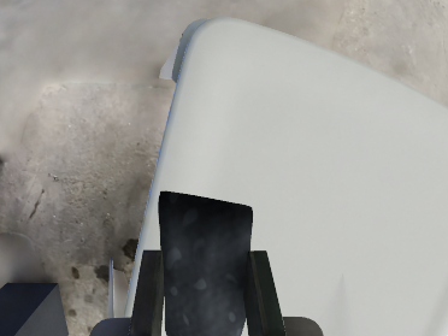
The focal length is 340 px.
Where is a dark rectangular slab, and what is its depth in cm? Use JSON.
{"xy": [196, 317], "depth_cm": 12.9}
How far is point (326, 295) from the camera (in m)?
0.27
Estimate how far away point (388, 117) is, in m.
0.23
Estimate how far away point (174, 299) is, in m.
0.13
